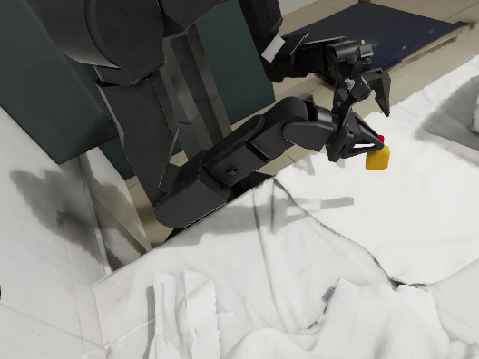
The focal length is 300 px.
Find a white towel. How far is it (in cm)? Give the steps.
Position in the image: (188, 342)
Opposite edges: (149, 350), (219, 350)
Apparent span = 219 − 149 = 70 px
Actual span ≈ 11.8 cm
Distance = focal length × actual span / apparent span = 300 × 11.8 / 70 = 50.6 cm
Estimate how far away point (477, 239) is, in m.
0.58
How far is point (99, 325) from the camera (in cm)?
62.3
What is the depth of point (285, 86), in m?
2.35
